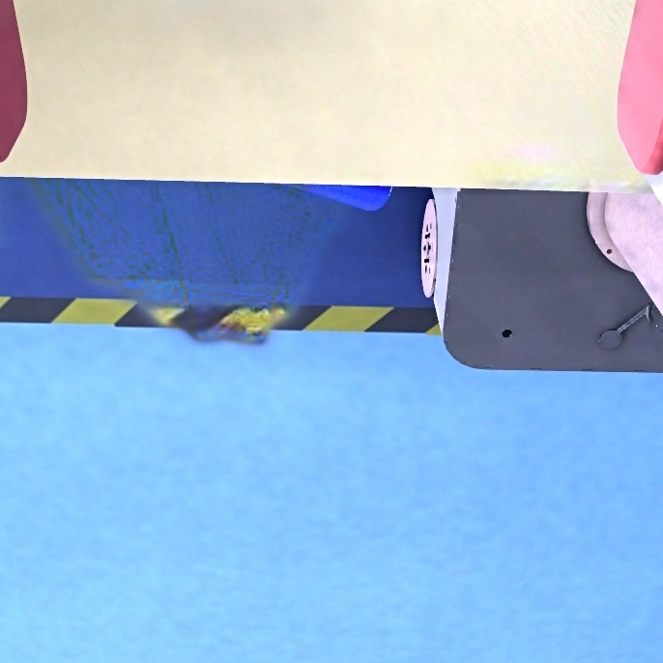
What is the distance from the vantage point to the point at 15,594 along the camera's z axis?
1.668 metres

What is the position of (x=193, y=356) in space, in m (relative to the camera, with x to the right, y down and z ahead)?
(-0.226, 0.040, 1.353)

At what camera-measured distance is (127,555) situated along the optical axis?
1.611 metres

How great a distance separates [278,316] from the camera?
51.73 inches

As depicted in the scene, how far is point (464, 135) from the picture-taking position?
324 mm

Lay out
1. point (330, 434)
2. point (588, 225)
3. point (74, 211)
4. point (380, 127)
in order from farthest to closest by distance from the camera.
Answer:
point (330, 434), point (74, 211), point (588, 225), point (380, 127)

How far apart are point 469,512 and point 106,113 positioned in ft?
4.472

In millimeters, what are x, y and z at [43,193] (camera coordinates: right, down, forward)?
(-417, -199, 1192)

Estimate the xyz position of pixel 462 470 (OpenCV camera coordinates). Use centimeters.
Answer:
(23.9, 25.3, 150.3)

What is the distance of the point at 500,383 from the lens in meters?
1.395

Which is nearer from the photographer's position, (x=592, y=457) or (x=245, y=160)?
(x=245, y=160)

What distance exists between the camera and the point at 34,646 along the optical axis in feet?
5.773

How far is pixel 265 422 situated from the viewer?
1.434m

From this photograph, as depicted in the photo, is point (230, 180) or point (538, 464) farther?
point (538, 464)

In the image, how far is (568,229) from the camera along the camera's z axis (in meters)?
0.963

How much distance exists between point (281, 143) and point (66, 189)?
3.106 feet

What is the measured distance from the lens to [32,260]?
1251 millimetres

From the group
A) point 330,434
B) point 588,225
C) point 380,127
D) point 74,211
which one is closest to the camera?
point 380,127

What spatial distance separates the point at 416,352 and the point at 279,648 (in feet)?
2.678

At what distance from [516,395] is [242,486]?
1.716 feet

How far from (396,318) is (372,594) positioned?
0.671m

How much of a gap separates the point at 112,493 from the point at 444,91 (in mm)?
1343

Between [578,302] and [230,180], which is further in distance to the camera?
[578,302]
